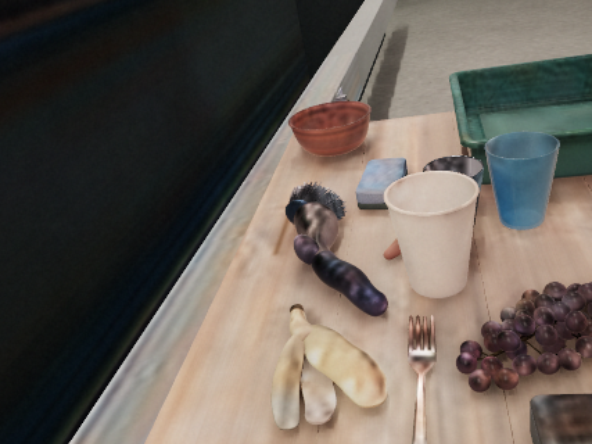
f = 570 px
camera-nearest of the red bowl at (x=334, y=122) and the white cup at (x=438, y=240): The white cup
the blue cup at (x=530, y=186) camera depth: 61.5 centimetres
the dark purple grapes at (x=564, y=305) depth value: 48.6 centimetres
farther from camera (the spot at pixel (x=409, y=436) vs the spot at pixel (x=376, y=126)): The spot at pixel (x=376, y=126)
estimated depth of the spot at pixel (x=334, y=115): 102.0 centimetres
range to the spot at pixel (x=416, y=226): 52.7 centimetres
